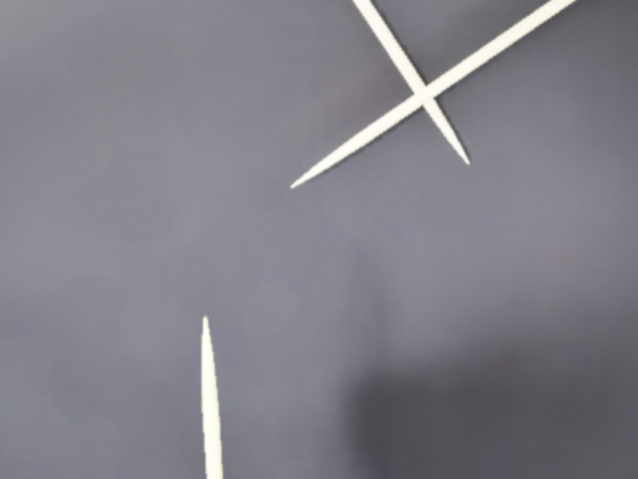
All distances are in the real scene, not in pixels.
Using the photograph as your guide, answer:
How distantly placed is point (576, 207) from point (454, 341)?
25 mm

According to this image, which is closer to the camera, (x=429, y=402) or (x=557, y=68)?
(x=557, y=68)

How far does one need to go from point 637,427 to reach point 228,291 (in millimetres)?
67

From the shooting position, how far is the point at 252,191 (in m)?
0.116

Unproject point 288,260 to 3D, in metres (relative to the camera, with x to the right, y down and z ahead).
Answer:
(-0.004, 0.003, 0.122)

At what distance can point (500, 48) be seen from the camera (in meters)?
0.106

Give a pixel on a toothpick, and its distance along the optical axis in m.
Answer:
(210, 401), 0.086 m

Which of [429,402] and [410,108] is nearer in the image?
[410,108]

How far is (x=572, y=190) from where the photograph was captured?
12.1 centimetres

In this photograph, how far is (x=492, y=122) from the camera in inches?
4.54

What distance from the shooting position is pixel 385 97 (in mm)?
112

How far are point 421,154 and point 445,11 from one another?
0.73 inches

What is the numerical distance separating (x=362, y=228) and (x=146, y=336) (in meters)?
0.034

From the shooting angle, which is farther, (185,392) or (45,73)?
(185,392)

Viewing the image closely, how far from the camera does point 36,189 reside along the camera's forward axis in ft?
0.370

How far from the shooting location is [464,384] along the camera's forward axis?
0.441 ft

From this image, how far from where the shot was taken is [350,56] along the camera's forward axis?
0.109 meters

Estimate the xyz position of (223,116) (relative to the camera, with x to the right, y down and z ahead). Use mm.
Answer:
(-12, -15, 111)
